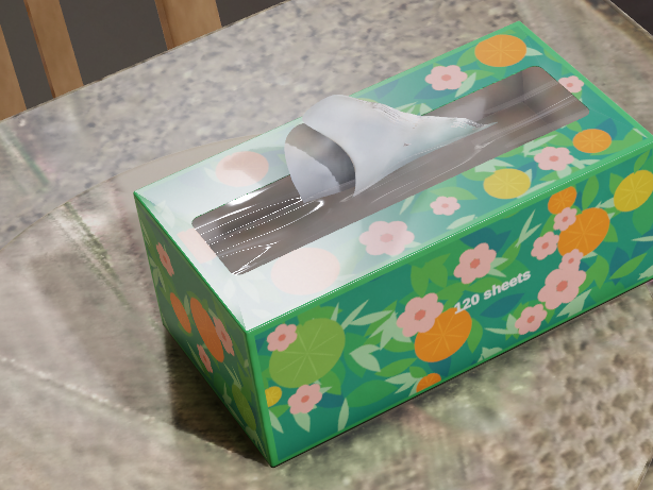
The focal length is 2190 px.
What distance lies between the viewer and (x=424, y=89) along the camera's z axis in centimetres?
109.9

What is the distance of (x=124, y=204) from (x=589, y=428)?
0.30 metres

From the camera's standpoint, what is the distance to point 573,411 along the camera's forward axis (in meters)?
1.05

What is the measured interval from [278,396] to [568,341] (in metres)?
0.16

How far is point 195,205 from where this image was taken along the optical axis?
1.05 metres

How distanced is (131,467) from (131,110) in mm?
285

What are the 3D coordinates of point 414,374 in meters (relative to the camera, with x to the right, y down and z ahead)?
(0.042, 0.063, 1.057)

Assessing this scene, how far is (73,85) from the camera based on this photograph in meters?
1.62

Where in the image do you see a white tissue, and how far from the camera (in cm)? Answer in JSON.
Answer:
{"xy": [360, 129], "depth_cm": 103.0}

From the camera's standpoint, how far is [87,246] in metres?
1.18

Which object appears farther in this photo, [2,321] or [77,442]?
[2,321]

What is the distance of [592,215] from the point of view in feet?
3.47

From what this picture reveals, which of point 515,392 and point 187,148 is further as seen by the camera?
point 187,148

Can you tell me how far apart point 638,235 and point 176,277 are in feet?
0.75

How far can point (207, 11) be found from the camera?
5.300ft

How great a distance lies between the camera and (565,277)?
3.520 ft

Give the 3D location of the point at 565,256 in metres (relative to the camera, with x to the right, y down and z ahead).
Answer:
(0.116, 0.006, 1.064)

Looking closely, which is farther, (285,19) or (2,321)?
(285,19)

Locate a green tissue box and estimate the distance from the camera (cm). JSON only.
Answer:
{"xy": [536, 184], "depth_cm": 103.5}
